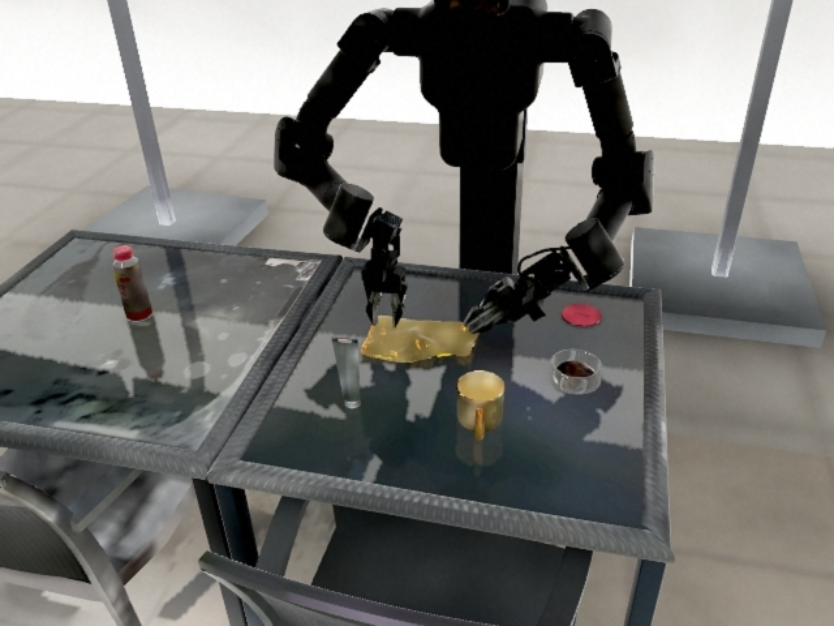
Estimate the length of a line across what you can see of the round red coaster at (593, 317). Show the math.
Physical size ≈ 9.1 cm
Edges: (561, 314), (600, 314)
Apparent size = 600 - 561 = 39 px
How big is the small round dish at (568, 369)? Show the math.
Physical size ≈ 10.7 cm
Edges: (548, 371), (601, 371)
Apparent size = 601 - 548 = 53 px
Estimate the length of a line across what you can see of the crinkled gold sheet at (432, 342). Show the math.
Physical size ≈ 24.6 cm
Edges: (367, 336), (474, 346)
Apparent size = sqrt((474 - 367)^2 + (346 - 336)^2) = 107 px
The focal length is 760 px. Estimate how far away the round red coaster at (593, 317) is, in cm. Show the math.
Depth = focal length * physical size / apparent size = 760 * 9.1 / 39 = 177.3 cm
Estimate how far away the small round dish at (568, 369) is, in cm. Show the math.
Depth = focal length * physical size / apparent size = 760 * 10.7 / 53 = 153.4 cm
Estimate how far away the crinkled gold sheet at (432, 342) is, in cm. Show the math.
Depth = focal length * physical size / apparent size = 760 * 24.6 / 107 = 174.7 cm
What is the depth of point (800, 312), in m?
2.907
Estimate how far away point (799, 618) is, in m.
1.917
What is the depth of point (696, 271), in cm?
317.2
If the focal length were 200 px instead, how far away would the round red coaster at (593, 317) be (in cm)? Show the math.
Depth = focal length * physical size / apparent size = 200 * 9.1 / 39 = 46.7 cm
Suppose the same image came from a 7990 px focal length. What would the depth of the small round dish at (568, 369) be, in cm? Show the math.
Depth = focal length * physical size / apparent size = 7990 * 10.7 / 53 = 1613.1 cm
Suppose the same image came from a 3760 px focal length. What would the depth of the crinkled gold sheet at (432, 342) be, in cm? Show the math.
Depth = focal length * physical size / apparent size = 3760 * 24.6 / 107 = 864.4 cm
